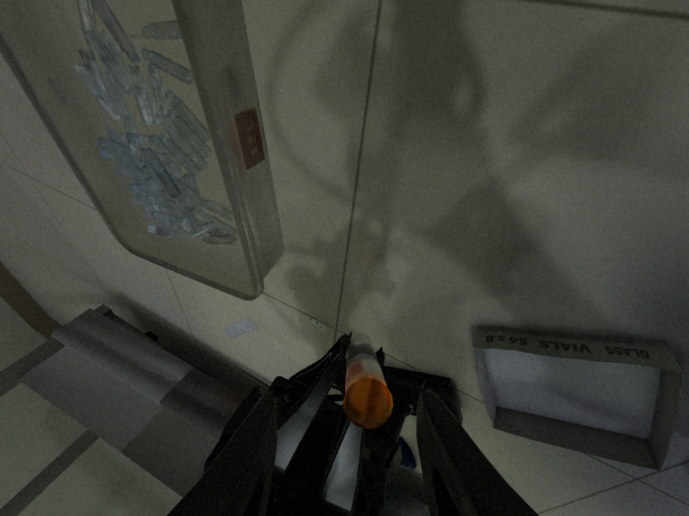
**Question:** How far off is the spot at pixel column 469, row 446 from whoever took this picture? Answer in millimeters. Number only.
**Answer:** 70

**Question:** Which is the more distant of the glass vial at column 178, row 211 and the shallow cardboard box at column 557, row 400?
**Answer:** glass vial

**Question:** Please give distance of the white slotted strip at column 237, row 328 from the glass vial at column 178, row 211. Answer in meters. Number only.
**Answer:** 0.315

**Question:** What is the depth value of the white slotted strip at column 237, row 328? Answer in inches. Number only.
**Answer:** 25.5

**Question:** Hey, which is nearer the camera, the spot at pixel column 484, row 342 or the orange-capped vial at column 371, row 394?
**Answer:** orange-capped vial at column 371, row 394

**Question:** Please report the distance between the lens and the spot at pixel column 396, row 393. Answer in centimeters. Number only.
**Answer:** 42.8

